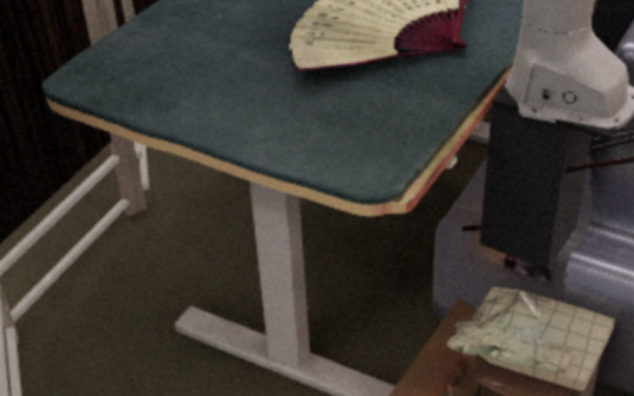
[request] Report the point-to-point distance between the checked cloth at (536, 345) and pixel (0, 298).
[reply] about 3.8 feet
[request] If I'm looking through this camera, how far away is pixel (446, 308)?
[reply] about 6.7 feet
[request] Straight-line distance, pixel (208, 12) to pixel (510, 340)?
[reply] about 2.8 feet
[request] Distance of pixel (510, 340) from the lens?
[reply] about 5.7 feet
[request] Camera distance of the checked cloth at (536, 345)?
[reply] about 5.7 feet
